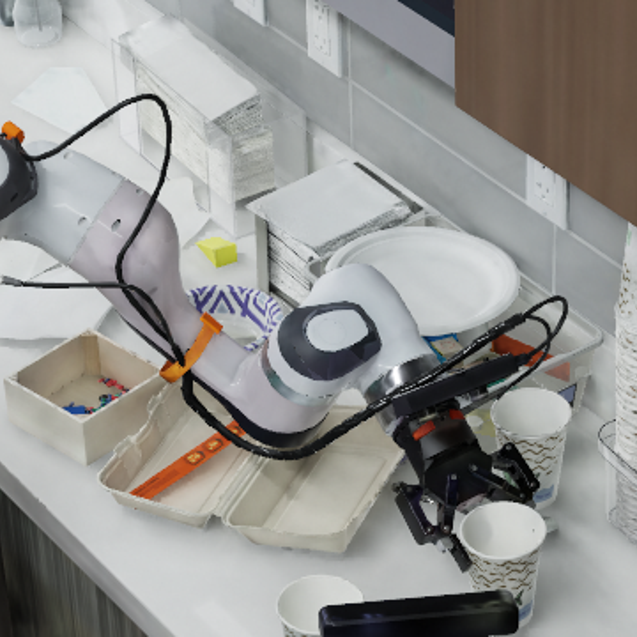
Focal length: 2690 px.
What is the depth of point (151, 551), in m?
2.918
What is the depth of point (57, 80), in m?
3.738
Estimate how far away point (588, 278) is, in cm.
305.2
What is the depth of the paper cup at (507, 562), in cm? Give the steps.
Physical size: about 7.3 cm
Edges: (469, 556), (537, 568)
Size in the image = sqrt((537 - 469)^2 + (568 - 556)^2) = 69 px
Distance from the camera = focal length * physical size / size in the image = 2690 * 7.3 / 69 = 284.6 cm
